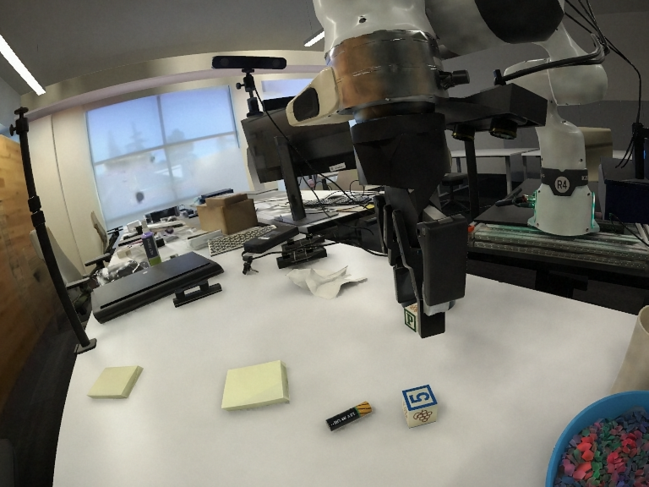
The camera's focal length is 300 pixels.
the wooden block at (422, 402)/the large carton at (232, 223) farther from lens ... The large carton.
relative depth the black laptop at (183, 276) wrt pixel (475, 314) ... 34.0 cm.
the large carton at (232, 223) → the black laptop at (183, 276) length ... 59.5 cm.
range offset pixel (450, 369) behind pixel (394, 62) ... 16.5 cm.
